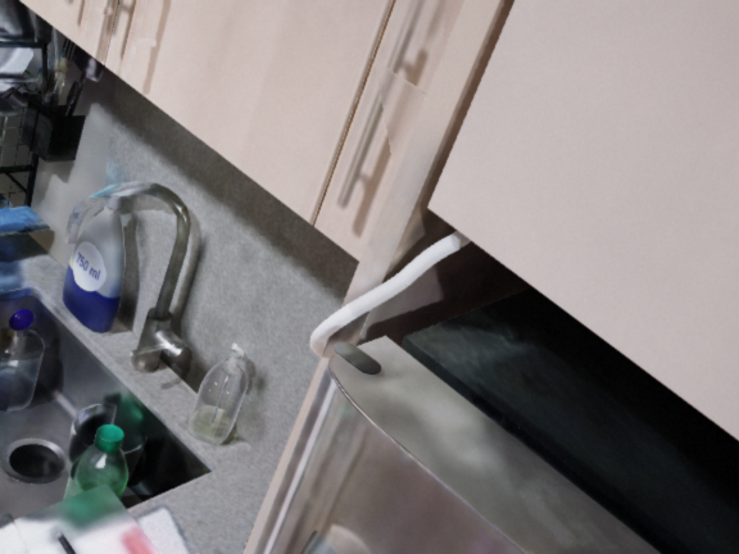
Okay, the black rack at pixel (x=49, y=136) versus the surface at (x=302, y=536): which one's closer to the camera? The surface at (x=302, y=536)
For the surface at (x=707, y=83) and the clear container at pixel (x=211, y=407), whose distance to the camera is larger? The clear container at pixel (x=211, y=407)
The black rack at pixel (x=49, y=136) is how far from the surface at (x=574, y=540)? 61.7 inches
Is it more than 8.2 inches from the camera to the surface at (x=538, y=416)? Yes
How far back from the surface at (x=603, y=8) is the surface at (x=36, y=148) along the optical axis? 54.5 inches
